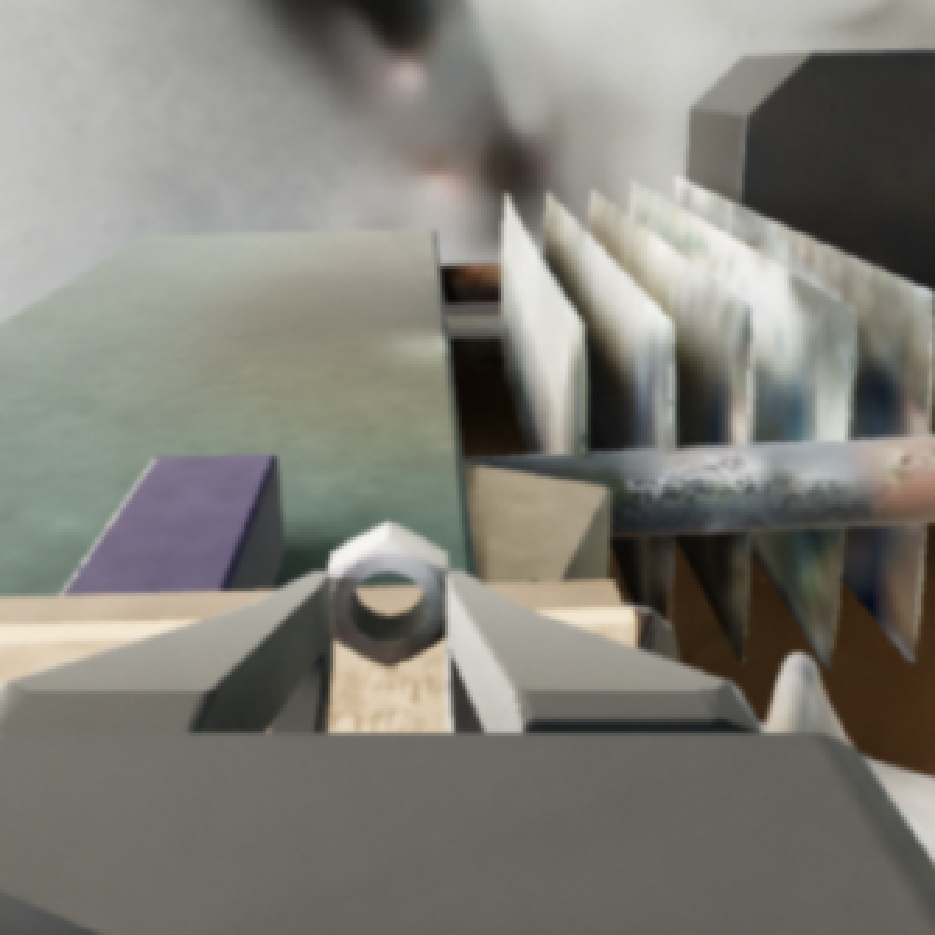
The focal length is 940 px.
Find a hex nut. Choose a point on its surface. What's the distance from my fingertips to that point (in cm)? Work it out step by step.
Where the fingertips would meet: pixel (389, 609), depth ≈ 15.1 cm
Hex nut: pixel (412, 558), depth ≈ 14.3 cm
Forward = object depth - fingertip depth = 14.3 - 15.1 = -0.8 cm
Right of the fingertips ≈ 0.4 cm
Down from the fingertips ≈ -1.0 cm
Distance = sqrt(forward^2 + right^2 + down^2) = sqrt((-0.8)^2 + 0.4^2 + (-1.0)^2) = 1.3 cm
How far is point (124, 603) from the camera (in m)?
0.25
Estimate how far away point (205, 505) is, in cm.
32.9
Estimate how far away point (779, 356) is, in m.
0.63
